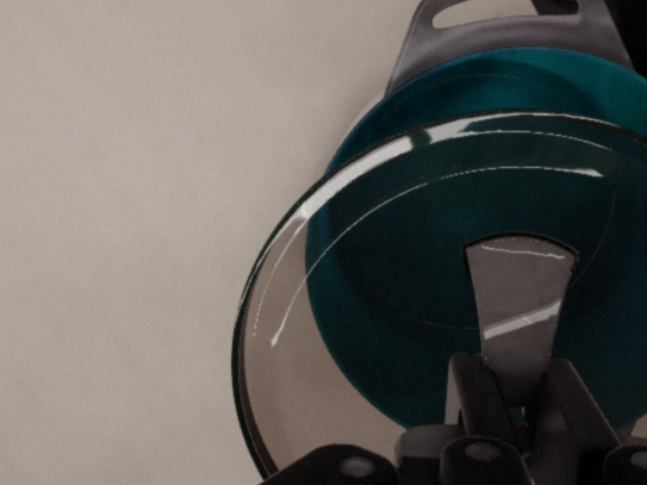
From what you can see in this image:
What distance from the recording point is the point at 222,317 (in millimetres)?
323

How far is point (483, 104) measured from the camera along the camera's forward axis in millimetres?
299

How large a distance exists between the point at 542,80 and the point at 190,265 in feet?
0.467

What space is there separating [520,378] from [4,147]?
0.225 m

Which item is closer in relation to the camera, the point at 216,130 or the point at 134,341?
the point at 216,130

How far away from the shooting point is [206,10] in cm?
29.6

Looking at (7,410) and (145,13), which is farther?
(7,410)

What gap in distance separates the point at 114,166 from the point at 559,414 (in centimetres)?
21.1

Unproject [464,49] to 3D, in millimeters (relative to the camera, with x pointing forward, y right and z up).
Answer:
(219, 36, 49)

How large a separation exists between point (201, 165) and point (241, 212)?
2.3 centimetres

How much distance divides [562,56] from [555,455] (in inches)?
4.62

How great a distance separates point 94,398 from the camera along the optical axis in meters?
0.332

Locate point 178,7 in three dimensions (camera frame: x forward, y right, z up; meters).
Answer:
(0.296, -0.051, 0.083)

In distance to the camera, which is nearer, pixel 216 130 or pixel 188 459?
pixel 216 130

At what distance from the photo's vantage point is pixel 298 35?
297 mm

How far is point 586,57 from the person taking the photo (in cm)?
21.8

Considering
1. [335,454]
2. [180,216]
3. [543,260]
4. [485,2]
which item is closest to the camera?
[335,454]

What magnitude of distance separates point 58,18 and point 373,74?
0.114 metres

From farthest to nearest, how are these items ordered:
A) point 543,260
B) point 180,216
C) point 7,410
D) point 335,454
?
1. point 7,410
2. point 180,216
3. point 543,260
4. point 335,454

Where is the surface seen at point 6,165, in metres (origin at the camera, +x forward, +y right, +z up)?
(0.311, -0.118, 0.029)

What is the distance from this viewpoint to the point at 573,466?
0.134 m

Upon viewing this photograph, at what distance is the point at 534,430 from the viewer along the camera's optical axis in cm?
16.1

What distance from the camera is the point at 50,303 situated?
32.4 centimetres
